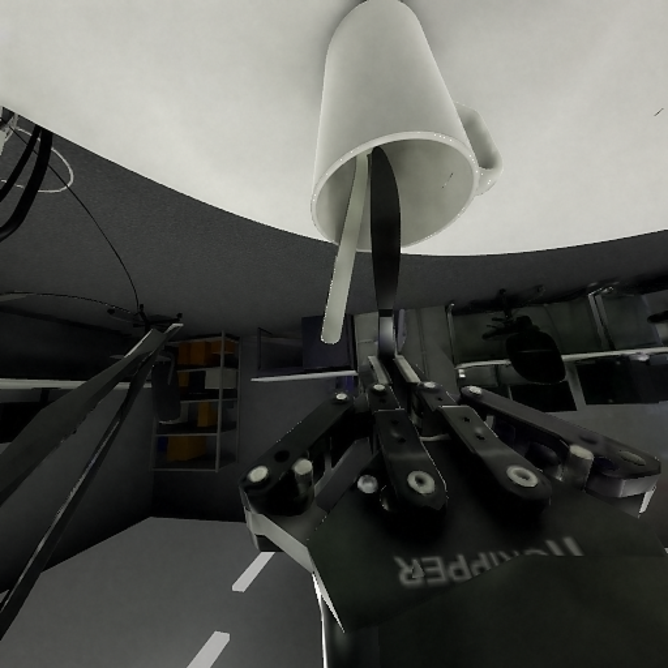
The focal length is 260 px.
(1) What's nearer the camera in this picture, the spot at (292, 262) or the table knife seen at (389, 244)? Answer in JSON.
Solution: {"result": "table knife seen at (389, 244)"}
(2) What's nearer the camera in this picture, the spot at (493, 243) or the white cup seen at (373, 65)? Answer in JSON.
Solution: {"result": "white cup seen at (373, 65)"}
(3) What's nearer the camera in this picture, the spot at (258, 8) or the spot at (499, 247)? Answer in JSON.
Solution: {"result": "spot at (258, 8)"}
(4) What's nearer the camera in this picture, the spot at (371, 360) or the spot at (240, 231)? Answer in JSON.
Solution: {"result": "spot at (371, 360)"}
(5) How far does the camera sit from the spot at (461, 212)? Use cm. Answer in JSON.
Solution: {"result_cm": 14.9}
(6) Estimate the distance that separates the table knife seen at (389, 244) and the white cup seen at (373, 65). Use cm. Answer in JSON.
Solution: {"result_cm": 7.9}
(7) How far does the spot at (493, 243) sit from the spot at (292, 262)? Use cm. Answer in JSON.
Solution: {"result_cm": 162.4}
